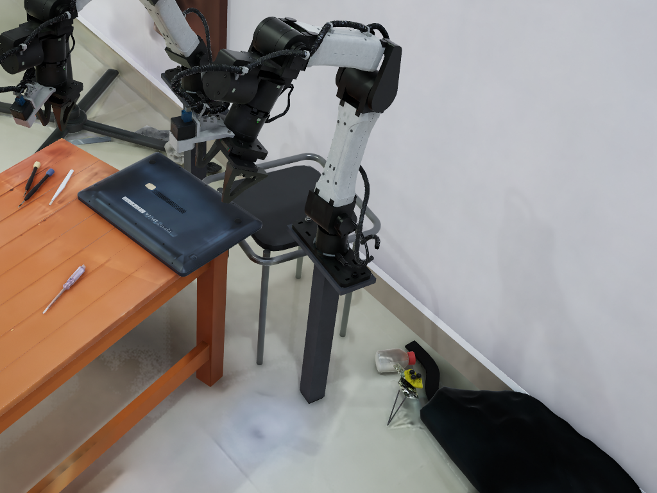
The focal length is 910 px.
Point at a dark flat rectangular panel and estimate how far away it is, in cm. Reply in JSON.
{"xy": [140, 244], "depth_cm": 176.5}
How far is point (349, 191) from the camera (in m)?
1.668
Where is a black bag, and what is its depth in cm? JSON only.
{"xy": [542, 447], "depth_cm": 190.7}
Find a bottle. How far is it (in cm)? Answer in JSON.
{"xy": [403, 357], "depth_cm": 214.9}
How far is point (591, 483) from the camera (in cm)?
184.9
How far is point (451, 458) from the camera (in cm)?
196.5
